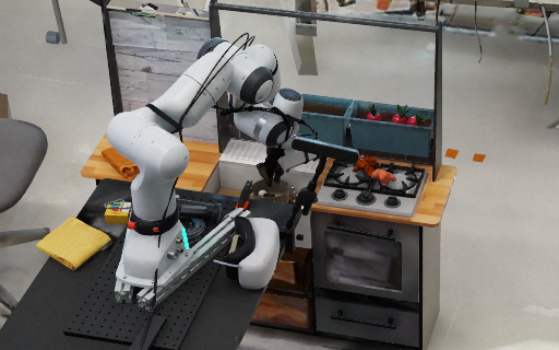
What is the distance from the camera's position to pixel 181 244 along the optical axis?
3.83 metres

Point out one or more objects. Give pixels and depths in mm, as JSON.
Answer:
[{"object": "orange red toy", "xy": [365, 163], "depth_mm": 4368}, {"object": "yellow cloth", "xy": [79, 236], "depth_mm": 3994}, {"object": "salmon pink toy", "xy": [387, 179], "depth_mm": 4320}, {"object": "drawer", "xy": [383, 319], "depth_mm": 4521}, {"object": "headset", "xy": [260, 238], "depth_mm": 3842}]

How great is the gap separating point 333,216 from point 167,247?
73.7 centimetres

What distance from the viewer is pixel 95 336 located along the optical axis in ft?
12.06

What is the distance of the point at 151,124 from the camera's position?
3664 mm

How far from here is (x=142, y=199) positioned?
3.71 meters

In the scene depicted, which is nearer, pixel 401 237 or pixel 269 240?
pixel 269 240

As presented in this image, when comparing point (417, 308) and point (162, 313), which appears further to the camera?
point (417, 308)

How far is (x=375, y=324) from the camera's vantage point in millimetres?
4492

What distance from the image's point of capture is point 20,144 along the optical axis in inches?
188.03

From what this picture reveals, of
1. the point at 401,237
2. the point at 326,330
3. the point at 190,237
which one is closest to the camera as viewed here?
the point at 190,237

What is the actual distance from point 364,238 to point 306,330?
443mm

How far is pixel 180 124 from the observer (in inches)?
143.28

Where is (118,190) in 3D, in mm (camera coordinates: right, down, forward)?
(-458, 45, 4192)

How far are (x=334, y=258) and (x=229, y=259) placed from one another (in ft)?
2.39

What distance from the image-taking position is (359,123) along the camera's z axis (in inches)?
173.01

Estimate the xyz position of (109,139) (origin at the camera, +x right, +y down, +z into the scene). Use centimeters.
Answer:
(-42.7, -8.9, 370.6)

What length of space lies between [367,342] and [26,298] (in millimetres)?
1225
